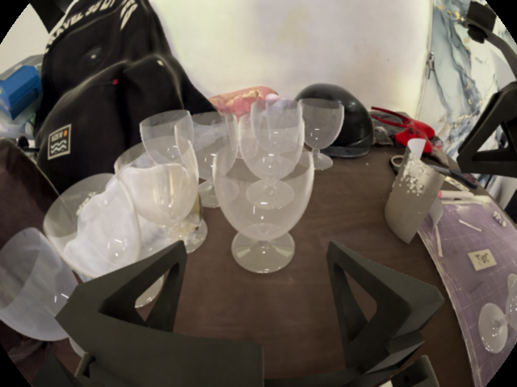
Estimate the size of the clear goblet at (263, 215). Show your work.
Actual size ≈ 12.7 cm
Opposite edges: (263, 136), (263, 273)
Apparent size = 273 − 136 = 137 px
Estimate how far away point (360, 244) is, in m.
0.207
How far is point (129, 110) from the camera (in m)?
0.258
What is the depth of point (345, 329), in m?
0.087
